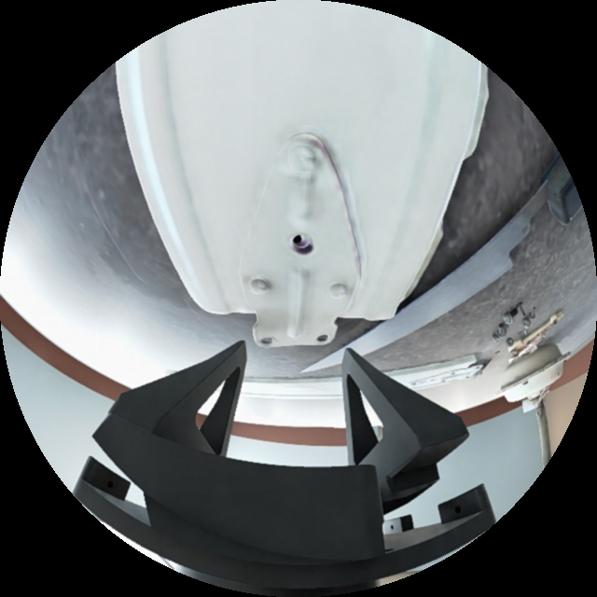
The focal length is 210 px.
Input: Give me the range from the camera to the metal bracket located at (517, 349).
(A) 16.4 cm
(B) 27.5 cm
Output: A
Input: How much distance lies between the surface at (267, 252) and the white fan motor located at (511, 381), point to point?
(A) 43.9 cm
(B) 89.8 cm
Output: A
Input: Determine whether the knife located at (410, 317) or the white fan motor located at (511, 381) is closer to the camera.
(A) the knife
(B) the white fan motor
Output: A
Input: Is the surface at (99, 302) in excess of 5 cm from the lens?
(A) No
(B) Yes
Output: B
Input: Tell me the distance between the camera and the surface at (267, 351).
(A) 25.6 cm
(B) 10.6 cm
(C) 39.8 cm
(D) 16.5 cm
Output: D
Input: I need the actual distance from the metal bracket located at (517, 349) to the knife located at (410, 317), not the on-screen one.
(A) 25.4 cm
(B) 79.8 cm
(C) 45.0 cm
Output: A
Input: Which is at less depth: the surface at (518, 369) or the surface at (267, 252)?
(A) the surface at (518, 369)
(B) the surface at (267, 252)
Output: B
